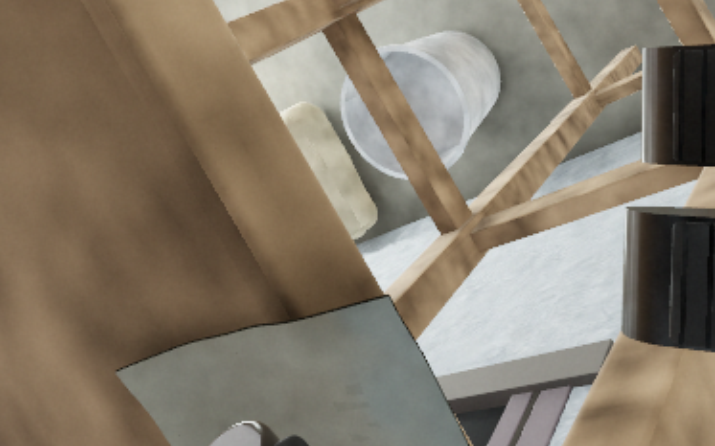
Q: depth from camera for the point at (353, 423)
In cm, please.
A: 13.8
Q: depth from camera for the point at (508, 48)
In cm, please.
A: 158.7
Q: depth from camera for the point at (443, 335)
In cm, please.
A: 108.5
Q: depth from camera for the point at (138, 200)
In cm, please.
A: 14.5
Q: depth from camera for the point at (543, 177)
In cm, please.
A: 86.4
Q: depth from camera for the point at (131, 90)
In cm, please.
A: 13.3
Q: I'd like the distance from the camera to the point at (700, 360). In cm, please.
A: 29.7
